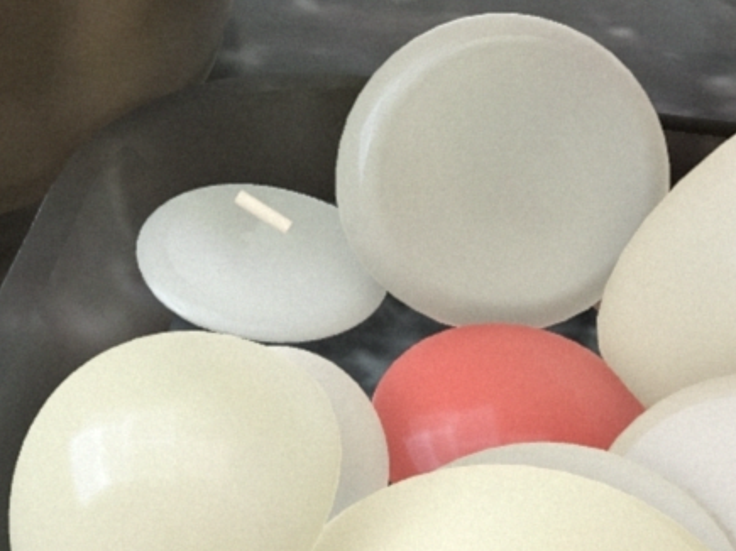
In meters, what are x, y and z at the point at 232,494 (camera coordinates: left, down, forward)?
(0.012, 0.019, 0.098)

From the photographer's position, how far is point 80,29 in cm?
15.7

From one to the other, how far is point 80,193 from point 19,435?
0.134 feet

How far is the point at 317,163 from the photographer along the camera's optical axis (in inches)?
6.94

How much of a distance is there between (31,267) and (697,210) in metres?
0.078

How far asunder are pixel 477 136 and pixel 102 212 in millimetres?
50

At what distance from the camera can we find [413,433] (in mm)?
132

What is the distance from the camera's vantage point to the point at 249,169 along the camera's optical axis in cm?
17.2

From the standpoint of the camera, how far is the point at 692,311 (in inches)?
5.10

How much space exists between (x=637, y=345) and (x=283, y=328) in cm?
4.2

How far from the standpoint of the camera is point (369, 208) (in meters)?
0.144

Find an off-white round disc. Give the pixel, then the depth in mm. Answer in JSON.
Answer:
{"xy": [484, 223], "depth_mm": 147}

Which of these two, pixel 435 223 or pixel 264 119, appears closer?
pixel 435 223

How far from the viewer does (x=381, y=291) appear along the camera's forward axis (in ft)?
0.504

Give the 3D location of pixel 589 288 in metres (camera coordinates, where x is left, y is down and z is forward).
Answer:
(-0.027, 0.002, 0.147)

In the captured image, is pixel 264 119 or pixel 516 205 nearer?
pixel 516 205

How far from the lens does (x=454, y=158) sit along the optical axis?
0.146m

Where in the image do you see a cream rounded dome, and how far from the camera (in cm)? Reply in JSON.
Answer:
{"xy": [195, 475], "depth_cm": 9.7}
